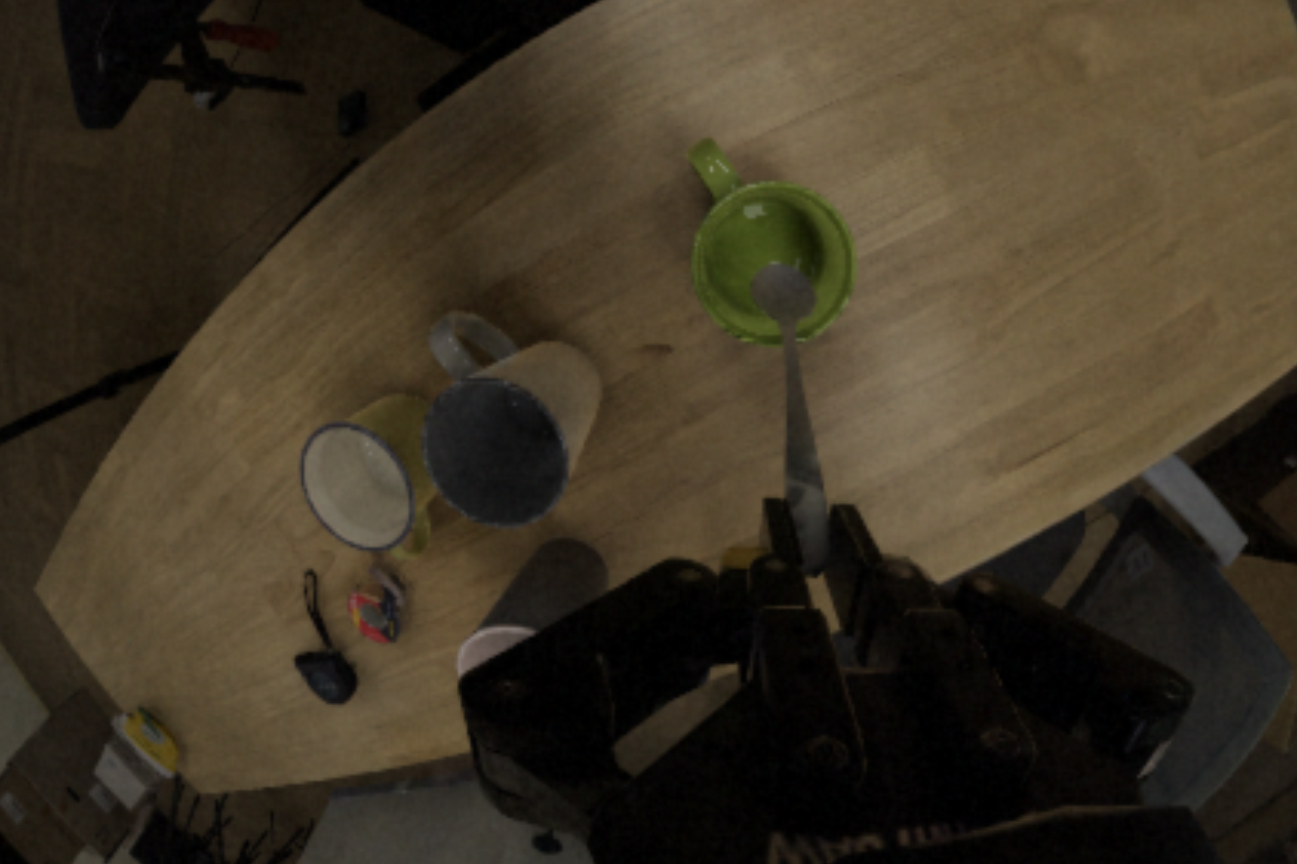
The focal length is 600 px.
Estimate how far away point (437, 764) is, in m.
1.55
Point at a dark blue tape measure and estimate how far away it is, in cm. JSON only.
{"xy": [321, 668], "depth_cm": 48.8}
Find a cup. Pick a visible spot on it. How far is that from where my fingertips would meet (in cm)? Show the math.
Where the fingertips would meet: pixel (805, 533), depth ≈ 16.9 cm
Cup: pixel (499, 444), depth ≈ 37.1 cm
Ahead = object depth - fingertip depth = 37.1 - 16.9 = 20.2 cm
Right of the fingertips ≈ -16.1 cm
Down from the fingertips ≈ -2.1 cm
Distance = √(ahead² + right² + down²) = √(20.2² + (-16.1)² + (-2.1)²) = 25.9 cm
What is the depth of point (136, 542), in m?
0.50
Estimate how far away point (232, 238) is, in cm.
101.6
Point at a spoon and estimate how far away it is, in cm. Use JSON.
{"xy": [776, 284], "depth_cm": 26.0}
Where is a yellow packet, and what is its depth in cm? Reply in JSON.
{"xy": [136, 727], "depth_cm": 60.1}
